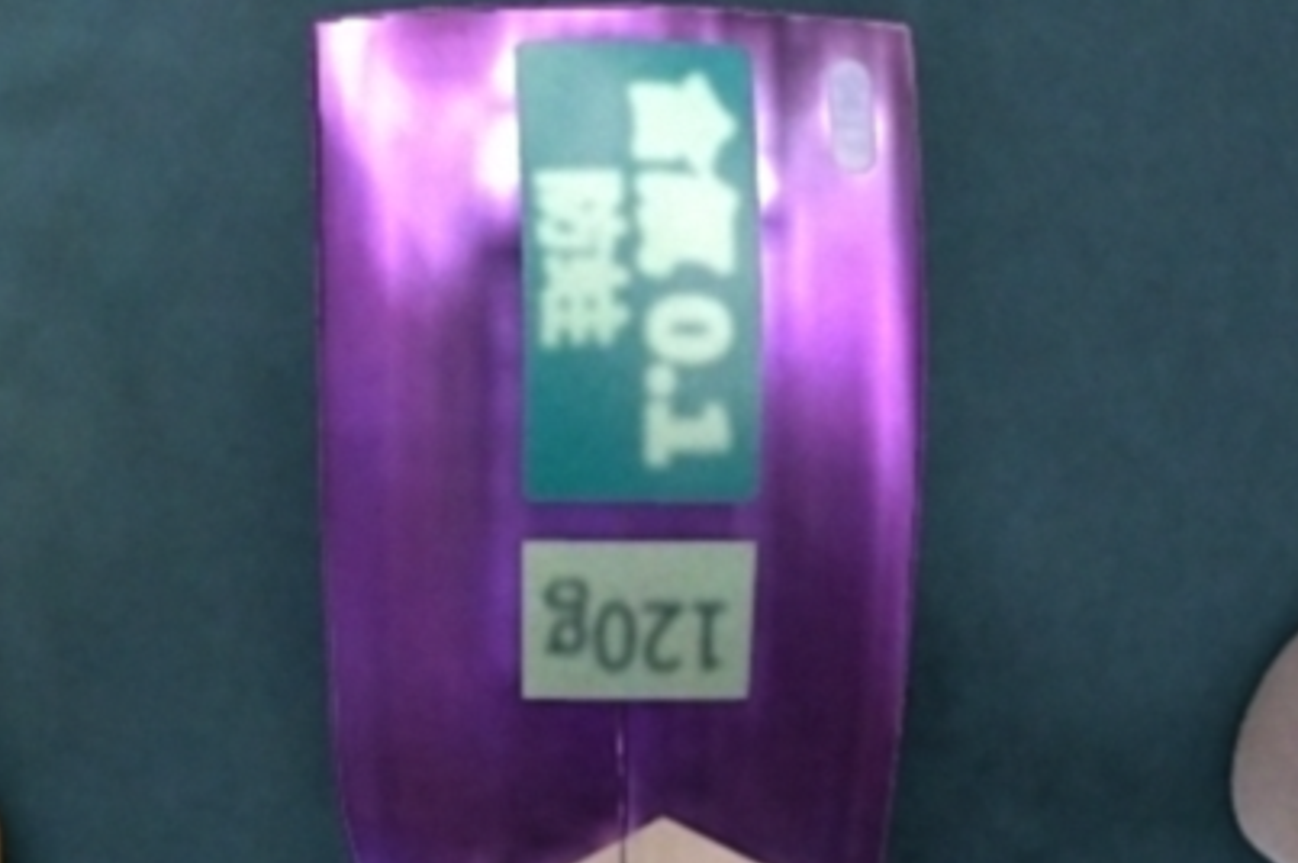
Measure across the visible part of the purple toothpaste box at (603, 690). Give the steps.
True span ≈ 5.3 cm
Edge pixels: (329, 697), (904, 684)
Span in pixels = √((904 − 329)² + (697 − 684)²) = 575 px
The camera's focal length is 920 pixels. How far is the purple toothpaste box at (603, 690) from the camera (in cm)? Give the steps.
Distance = focal length × true span / span in pixels = 920 × 5.3 / 575 = 8.5 cm
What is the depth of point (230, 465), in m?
0.12
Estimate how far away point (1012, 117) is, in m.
0.11
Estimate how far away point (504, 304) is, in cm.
7.7
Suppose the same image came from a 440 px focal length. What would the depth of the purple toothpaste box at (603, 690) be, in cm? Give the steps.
Distance = focal length × true span / span in pixels = 440 × 5.3 / 575 = 4.1 cm
